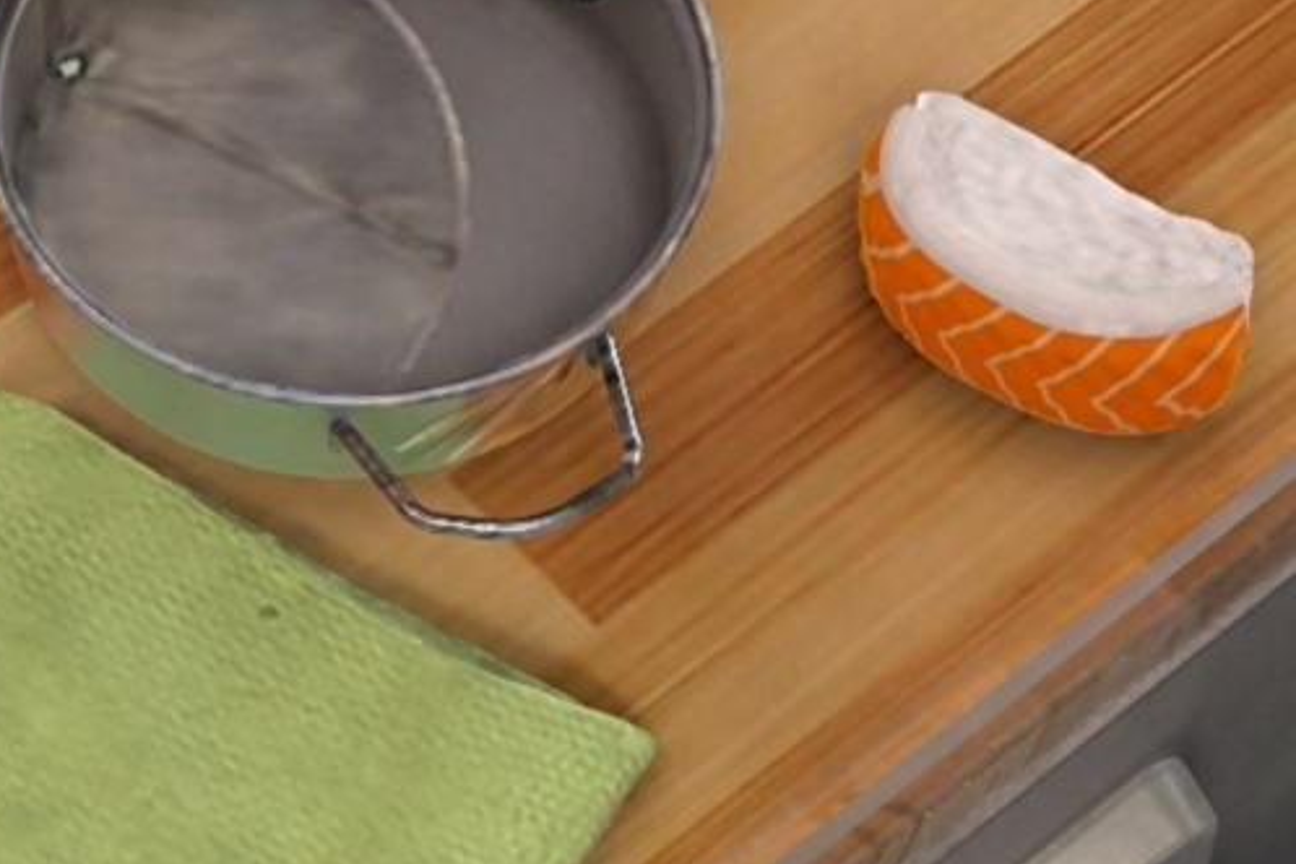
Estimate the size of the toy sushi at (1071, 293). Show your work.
Actual size ≈ 5.6 cm
Opposite edges: (859, 187), (1235, 375)
Size in the image = sqrt((1235 - 859)^2 + (375 - 187)^2) = 420 px
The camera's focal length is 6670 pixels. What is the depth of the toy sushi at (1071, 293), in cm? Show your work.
Depth = focal length * actual size / size in the image = 6670 * 5.6 / 420 = 88.9 cm
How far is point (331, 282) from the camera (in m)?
0.88
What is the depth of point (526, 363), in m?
0.84
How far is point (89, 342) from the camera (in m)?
0.86
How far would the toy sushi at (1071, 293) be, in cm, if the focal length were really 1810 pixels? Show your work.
Depth = focal length * actual size / size in the image = 1810 * 5.6 / 420 = 24.1 cm
